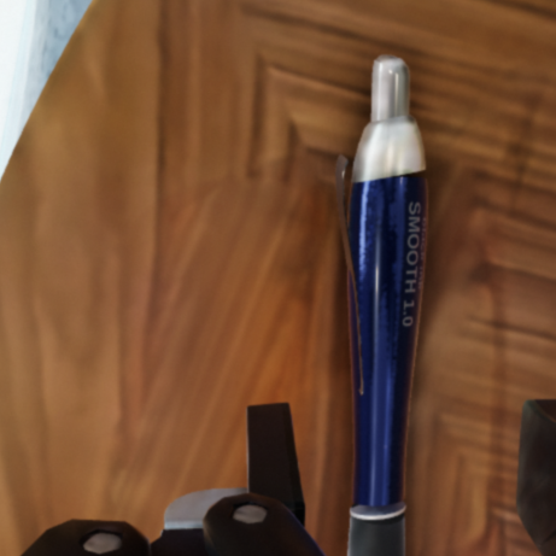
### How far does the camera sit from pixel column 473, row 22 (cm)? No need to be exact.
19 cm.

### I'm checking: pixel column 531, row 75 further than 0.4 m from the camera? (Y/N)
N.

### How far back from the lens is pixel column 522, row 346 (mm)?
203 mm.

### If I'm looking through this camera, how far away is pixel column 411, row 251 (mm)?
184 mm.

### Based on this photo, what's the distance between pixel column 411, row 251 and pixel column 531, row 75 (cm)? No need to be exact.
4 cm.

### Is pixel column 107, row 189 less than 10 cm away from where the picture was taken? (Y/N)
N.

